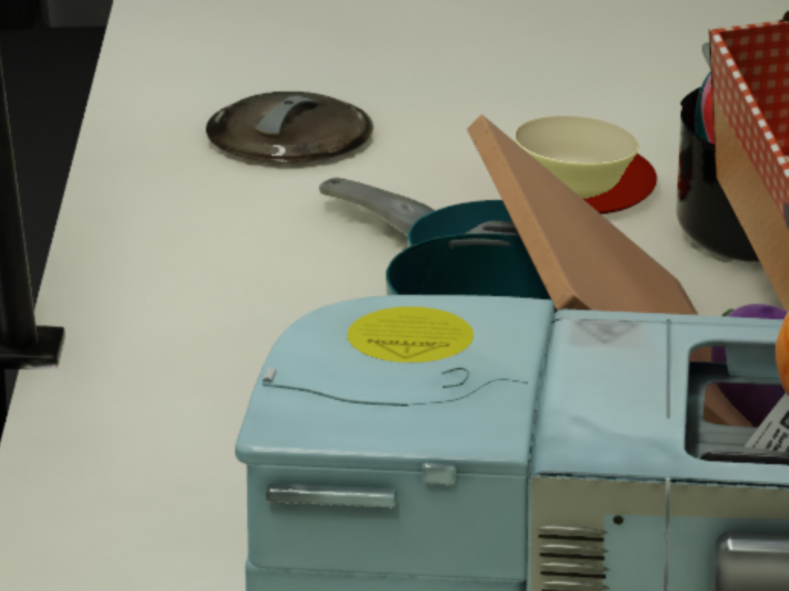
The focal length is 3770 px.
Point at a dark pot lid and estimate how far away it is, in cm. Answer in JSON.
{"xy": [270, 139], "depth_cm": 254.7}
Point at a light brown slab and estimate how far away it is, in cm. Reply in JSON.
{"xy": [562, 258], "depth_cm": 211.5}
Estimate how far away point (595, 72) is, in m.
2.668
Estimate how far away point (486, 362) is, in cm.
182.0
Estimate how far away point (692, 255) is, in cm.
240.1
